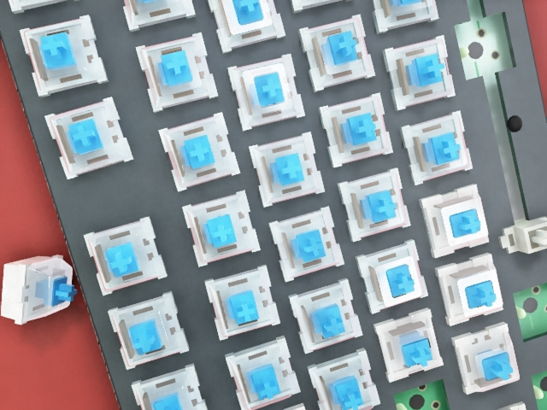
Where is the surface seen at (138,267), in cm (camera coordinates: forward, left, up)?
(11.8, 3.1, -1.4)

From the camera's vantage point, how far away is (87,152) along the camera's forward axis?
0.375ft

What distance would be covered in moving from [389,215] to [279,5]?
56 millimetres

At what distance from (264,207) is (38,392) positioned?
3.33 inches

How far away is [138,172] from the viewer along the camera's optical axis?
0.121m

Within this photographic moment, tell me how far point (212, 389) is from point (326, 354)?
0.030 meters

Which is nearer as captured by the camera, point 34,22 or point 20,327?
point 34,22

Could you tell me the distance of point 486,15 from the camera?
0.422 ft

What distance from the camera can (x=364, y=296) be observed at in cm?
13.1

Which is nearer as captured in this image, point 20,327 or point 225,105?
point 225,105

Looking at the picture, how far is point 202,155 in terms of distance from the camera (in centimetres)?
11.2

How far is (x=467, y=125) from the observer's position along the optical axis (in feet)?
0.428

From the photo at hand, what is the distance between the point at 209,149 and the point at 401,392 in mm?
84

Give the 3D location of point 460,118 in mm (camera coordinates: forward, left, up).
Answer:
(127, -47, 22)

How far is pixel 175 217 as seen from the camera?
0.123 metres

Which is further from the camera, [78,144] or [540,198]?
[540,198]

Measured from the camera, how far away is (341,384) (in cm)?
12.5

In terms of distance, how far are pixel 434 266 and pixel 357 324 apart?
25mm

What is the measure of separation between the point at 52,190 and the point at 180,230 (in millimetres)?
31

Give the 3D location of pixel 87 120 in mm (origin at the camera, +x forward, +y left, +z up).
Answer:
(112, 41, 19)

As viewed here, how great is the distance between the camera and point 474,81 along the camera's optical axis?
0.425 feet
